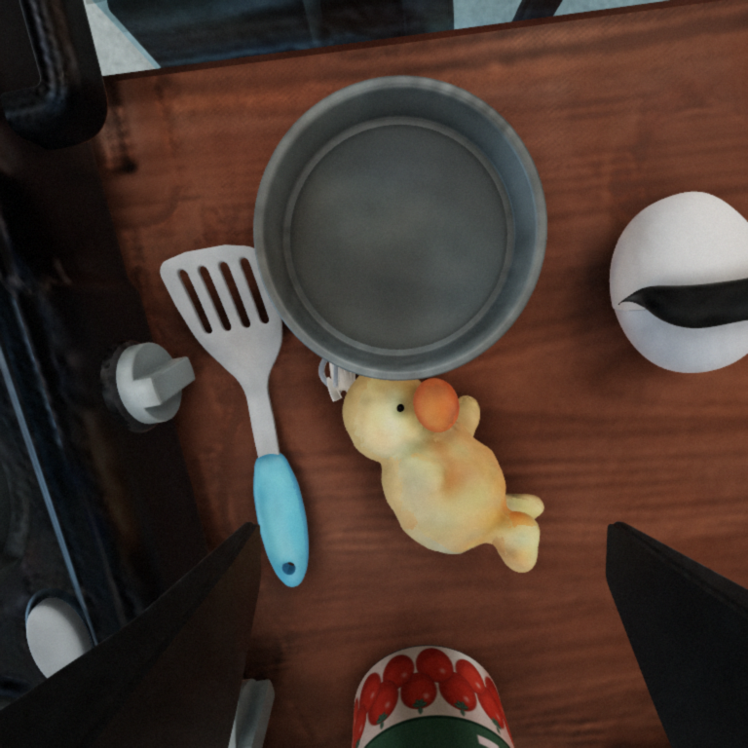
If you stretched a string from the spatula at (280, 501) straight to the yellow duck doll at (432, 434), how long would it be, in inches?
2.6
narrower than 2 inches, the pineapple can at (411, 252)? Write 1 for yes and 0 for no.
0
